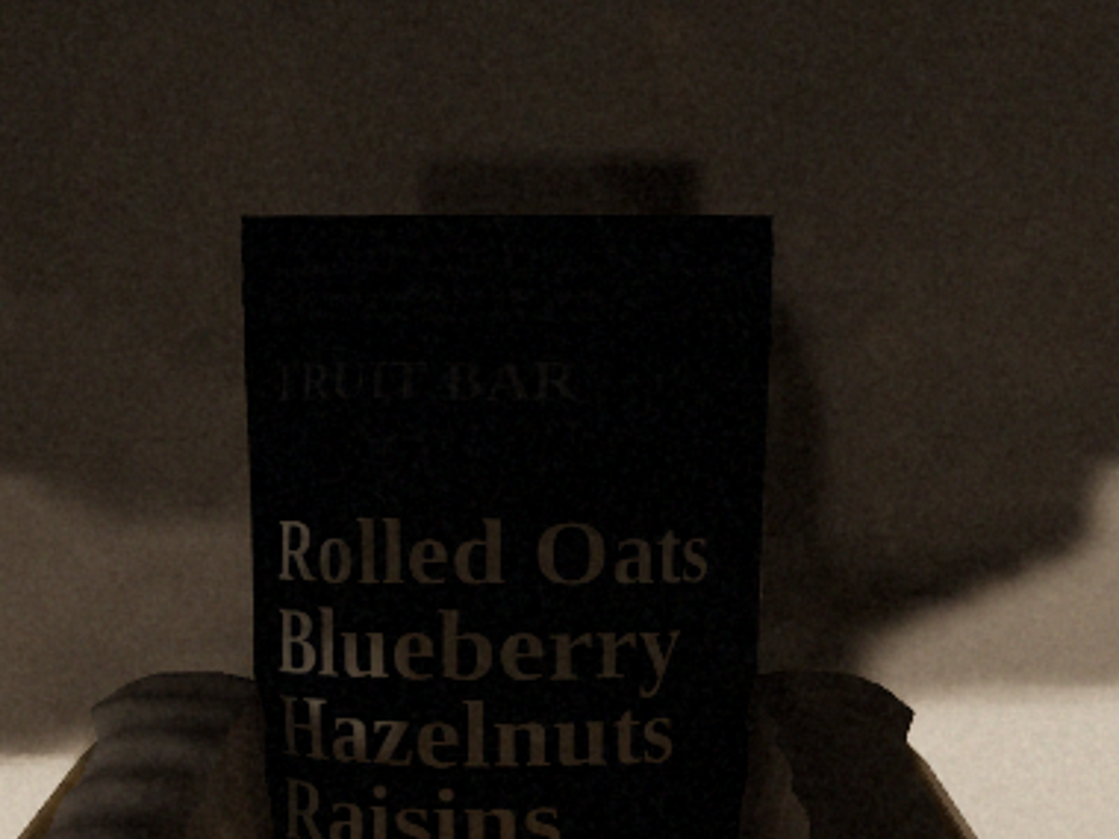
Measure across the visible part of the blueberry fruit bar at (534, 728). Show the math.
Physical size ≈ 5.4 cm
Edges: (265, 728), (747, 728)
Size in the image = 747 - 265 = 482 px
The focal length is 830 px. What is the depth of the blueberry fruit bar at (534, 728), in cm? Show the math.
Distance from the camera = focal length · physical size / size in the image = 830 · 5.4 / 482 = 9.3 cm
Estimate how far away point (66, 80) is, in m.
0.205
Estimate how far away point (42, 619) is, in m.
0.219
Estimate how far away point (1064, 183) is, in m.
0.192
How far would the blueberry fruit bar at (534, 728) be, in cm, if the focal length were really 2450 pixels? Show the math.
Distance from the camera = focal length · physical size / size in the image = 2450 · 5.4 / 482 = 27.4 cm
